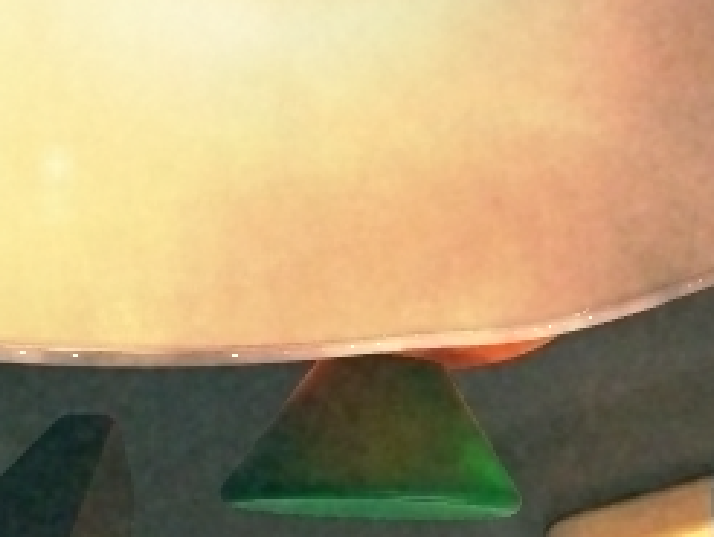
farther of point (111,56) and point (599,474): point (599,474)
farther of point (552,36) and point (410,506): point (410,506)
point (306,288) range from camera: 4 inches
